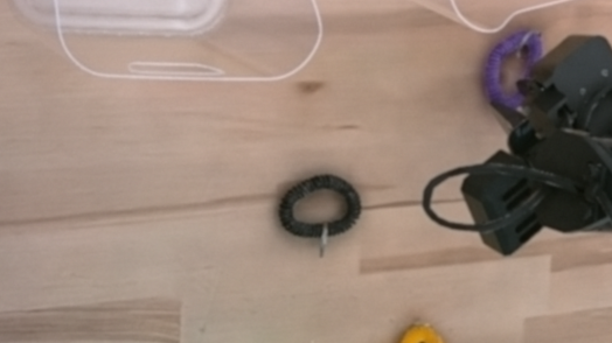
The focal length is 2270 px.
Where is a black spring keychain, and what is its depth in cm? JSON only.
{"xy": [317, 228], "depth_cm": 148.7}
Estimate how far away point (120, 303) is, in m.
1.426
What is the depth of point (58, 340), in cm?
140.5
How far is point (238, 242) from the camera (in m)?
1.467
